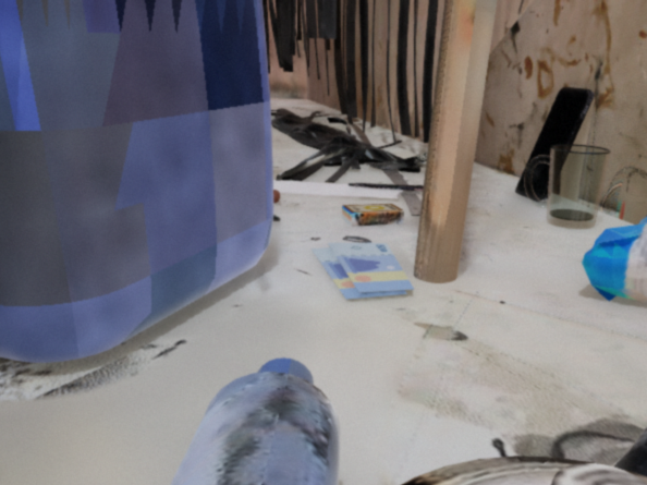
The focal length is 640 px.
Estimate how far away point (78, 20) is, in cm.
31.6
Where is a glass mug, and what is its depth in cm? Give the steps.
Pixel: (584, 180)
Opposite edges: (554, 225), (571, 143)
Apparent size = sqrt((571 - 554)^2 + (225 - 143)^2) = 84 px
Real size ≈ 10.1 cm
Distance = focal length * real size / apparent size = 640 * 10.1 / 84 = 77.0 cm
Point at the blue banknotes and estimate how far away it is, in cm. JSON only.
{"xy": [377, 273], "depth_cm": 54.2}
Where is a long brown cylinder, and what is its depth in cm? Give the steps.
Pixel: (461, 85)
Opposite edges: (429, 137), (475, 143)
Apparent size = sqrt((475 - 429)^2 + (143 - 137)^2) = 46 px
Real size ≈ 3.7 cm
Distance = focal length * real size / apparent size = 640 * 3.7 / 46 = 51.5 cm
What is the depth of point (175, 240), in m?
0.413
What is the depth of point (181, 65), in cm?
39.4
